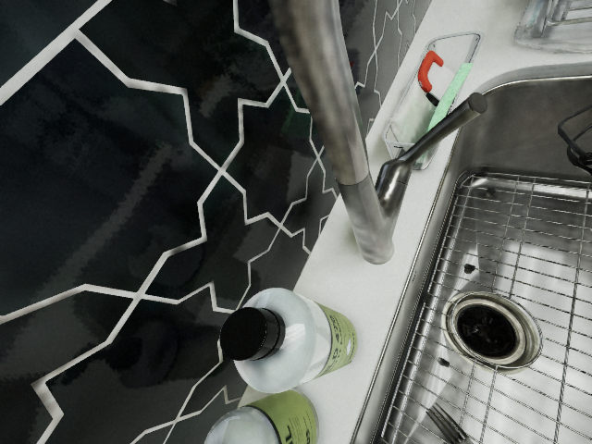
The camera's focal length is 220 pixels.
**Distance of point (134,426) relative to the sink bottom grid at pixel (458,191)? Use a full sentence.**
The sink bottom grid at pixel (458,191) and point (134,426) are 653 mm apart.

**Is the sink bottom grid at pixel (458,191) nearer to the camera than the bottle at pixel (325,351), or the other way round? Use a full sentence.**
Comparing the bottle at pixel (325,351) and the sink bottom grid at pixel (458,191), the smaller distance from the camera belongs to the bottle.

**Which is closest to the camera between point (107,203) and point (519,29)? Use a full sentence.**
Between point (107,203) and point (519,29), the one that comes first in depth is point (107,203).

**Farther one, point (134,426) or point (23,382)? Use a full sentence.**
Comparing how far point (134,426) and point (23,382) are from the camera, the farther is point (134,426).

**Report the depth value at point (187,154). Tell me briefly.**
Along the camera's viewing axis, point (187,154) is 151 mm out.

